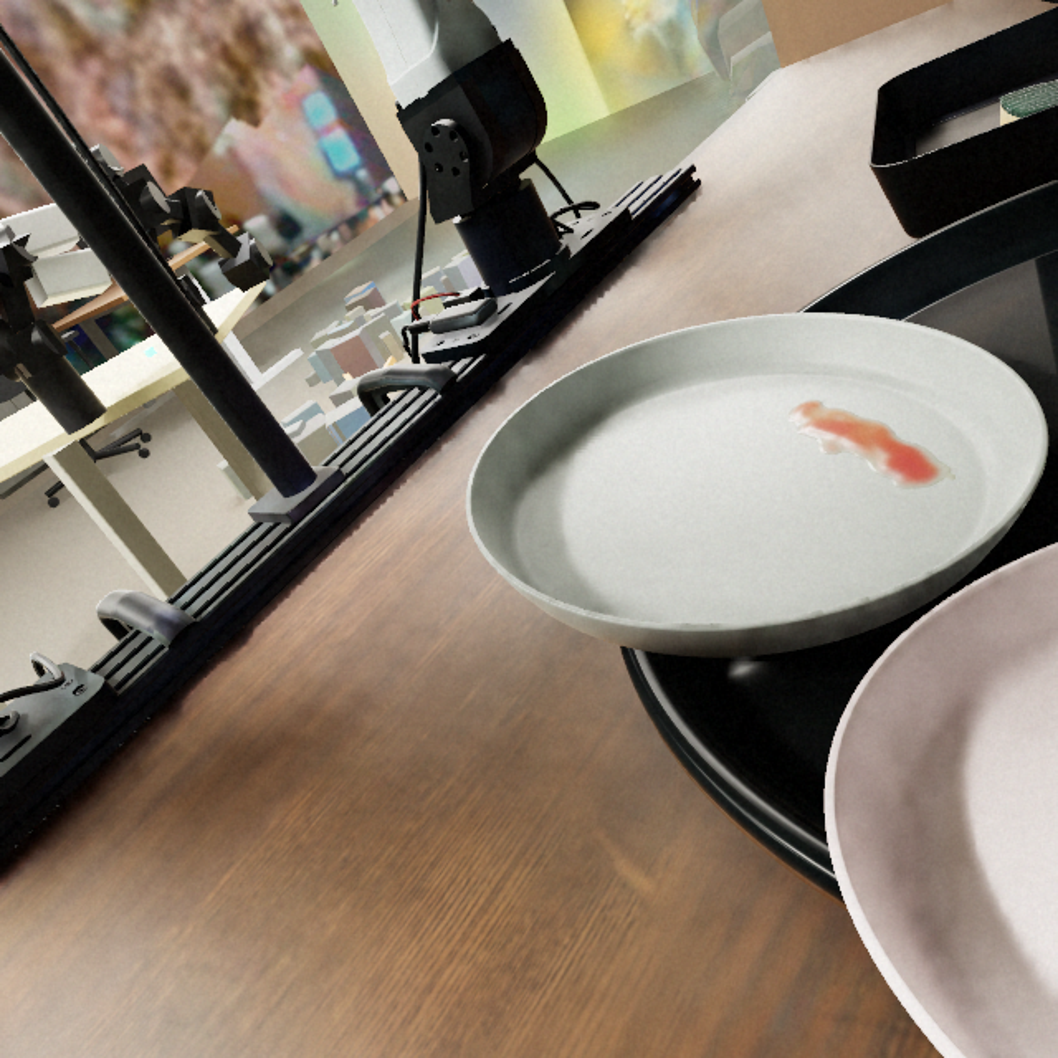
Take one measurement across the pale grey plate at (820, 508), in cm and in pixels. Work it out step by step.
Physical size ≈ 18.0 cm
Edge pixels: (469, 526), (1047, 444)
Size in the image = √((1047 − 469)² + (526 − 444)²) = 584 px
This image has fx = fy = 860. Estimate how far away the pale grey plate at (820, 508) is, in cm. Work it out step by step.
Distance from the camera = focal length × physical size / size in the image = 860 × 18.0 / 584 = 26.5 cm
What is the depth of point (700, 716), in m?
0.226
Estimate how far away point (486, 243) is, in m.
0.597
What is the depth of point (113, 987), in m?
0.277
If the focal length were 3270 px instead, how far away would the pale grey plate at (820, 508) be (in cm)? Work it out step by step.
Distance from the camera = focal length × physical size / size in the image = 3270 × 18.0 / 584 = 100.8 cm
